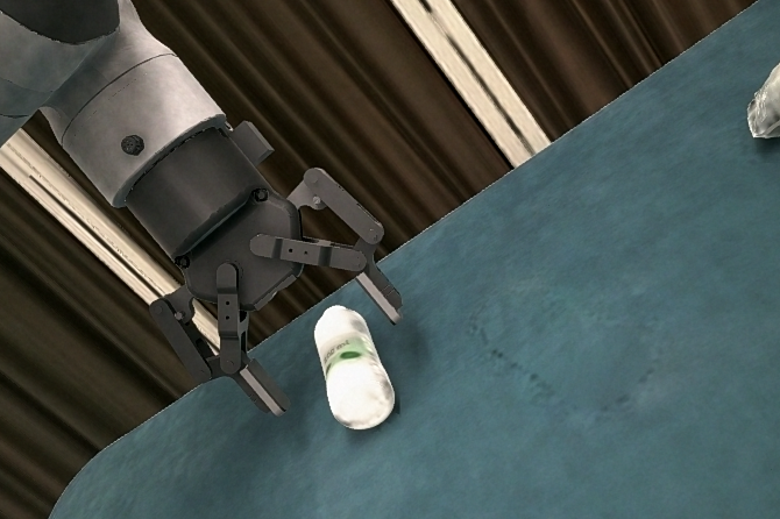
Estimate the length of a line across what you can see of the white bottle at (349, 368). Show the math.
Physical size ≈ 3.5 cm
Edge pixels: (325, 377), (379, 359)
Size in the image = √((379 − 325)² + (377 − 359)²) = 57 px
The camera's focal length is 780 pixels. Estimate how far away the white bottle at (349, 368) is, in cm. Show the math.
Depth = focal length × physical size ÷ size in the image = 780 × 3.5 ÷ 57 = 47.9 cm
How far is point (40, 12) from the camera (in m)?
0.354
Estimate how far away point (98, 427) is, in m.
1.043
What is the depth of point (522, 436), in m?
0.383
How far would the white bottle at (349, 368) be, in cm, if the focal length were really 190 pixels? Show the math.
Depth = focal length × physical size ÷ size in the image = 190 × 3.5 ÷ 57 = 11.7 cm
